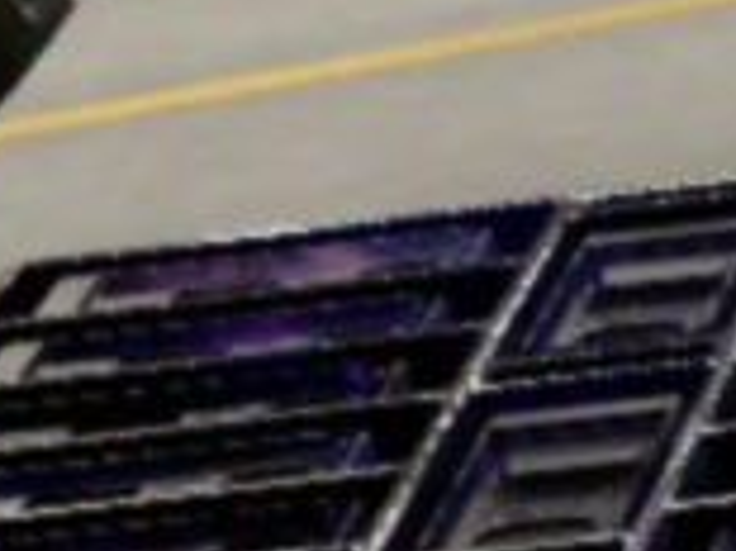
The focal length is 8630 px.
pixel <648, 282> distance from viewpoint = 1.9 m
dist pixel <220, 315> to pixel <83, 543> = 0.2 m
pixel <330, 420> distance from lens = 1.8 m
